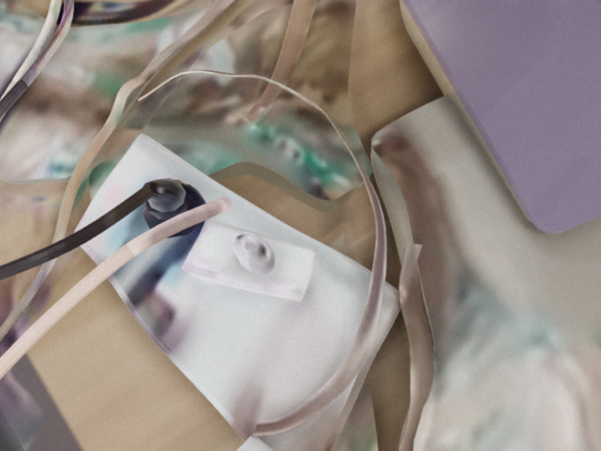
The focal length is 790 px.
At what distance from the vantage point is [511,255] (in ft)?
1.031

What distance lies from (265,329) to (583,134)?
149 millimetres

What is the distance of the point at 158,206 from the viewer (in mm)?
295

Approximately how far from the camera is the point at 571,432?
28.9cm

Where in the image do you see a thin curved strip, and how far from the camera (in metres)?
(364,329), 0.307 metres

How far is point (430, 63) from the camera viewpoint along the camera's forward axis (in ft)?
1.161

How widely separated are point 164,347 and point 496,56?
0.181m

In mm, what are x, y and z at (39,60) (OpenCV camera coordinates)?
(-111, -70, 337)

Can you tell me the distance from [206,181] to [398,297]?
92 millimetres

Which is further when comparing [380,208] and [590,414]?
[380,208]

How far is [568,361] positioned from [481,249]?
5.4 cm

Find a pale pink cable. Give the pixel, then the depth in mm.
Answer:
[143, 244], 219 mm

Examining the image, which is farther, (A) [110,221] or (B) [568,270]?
(B) [568,270]

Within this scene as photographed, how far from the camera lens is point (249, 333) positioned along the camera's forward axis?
318 mm

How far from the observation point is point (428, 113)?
0.347m

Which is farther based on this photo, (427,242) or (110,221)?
(427,242)

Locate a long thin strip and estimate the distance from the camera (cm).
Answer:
[199, 26], 36.4 cm

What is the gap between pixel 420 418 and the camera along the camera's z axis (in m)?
0.308

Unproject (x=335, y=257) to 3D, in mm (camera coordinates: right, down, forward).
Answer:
(14, 13, 322)

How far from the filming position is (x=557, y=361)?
29.3 cm
